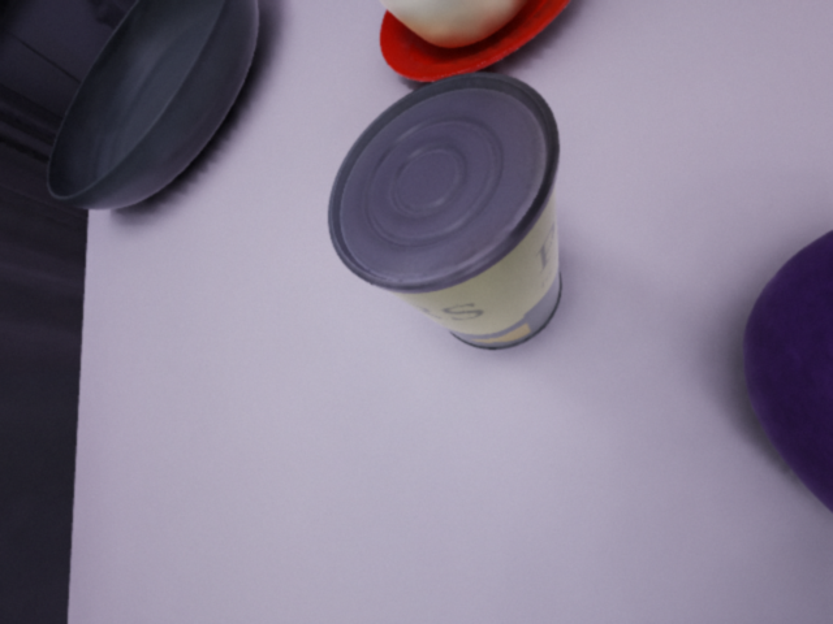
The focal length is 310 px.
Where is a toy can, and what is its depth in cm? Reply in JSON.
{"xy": [447, 187], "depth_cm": 5.3}
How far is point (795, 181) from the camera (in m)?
0.08
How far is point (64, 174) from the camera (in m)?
0.28
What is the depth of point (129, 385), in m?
0.19
